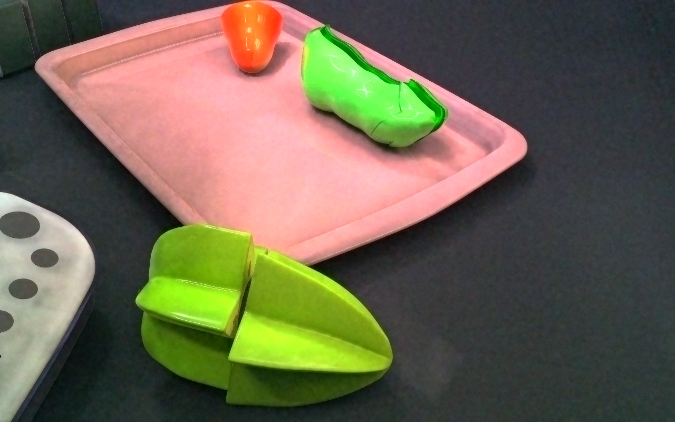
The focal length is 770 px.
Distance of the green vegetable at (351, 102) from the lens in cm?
34.2 centimeters from the camera.
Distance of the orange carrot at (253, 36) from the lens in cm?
39.3 centimeters from the camera.
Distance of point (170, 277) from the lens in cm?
22.4 centimeters from the camera.
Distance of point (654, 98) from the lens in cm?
39.0 centimeters from the camera.
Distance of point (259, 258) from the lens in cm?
21.5 centimeters from the camera.
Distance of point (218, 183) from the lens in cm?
32.3 centimeters from the camera.
